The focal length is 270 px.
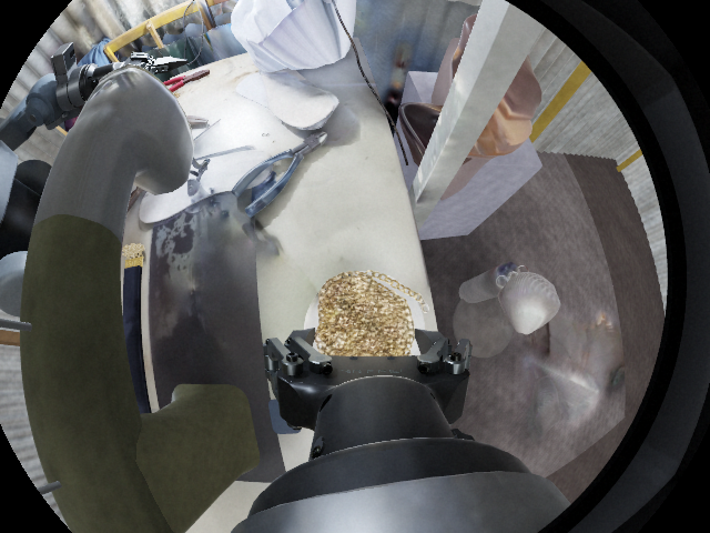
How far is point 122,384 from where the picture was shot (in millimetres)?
118

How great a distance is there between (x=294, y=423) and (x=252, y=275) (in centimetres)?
24.0

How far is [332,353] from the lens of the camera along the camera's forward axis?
21.6 centimetres

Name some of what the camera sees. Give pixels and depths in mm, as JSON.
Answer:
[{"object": "insole", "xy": [307, 111], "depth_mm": 361}, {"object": "red handled pliers", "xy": [183, 79], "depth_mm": 406}]

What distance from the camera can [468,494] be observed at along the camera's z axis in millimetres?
23

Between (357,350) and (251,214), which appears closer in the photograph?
(357,350)

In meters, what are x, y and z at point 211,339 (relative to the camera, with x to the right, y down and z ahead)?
(-0.180, 0.091, 0.294)

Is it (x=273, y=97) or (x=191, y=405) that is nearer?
(x=191, y=405)

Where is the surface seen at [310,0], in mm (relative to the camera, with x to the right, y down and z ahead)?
(-67, -394, 253)

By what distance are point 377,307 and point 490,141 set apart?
0.281 m

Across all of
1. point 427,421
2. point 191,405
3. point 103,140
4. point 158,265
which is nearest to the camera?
point 427,421

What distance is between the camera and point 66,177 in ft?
0.312

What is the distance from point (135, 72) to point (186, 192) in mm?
219

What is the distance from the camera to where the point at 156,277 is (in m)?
0.310

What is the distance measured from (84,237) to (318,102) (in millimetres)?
367

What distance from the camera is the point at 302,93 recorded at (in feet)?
1.253

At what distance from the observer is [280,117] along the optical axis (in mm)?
367

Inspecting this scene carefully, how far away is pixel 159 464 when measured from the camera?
118 millimetres
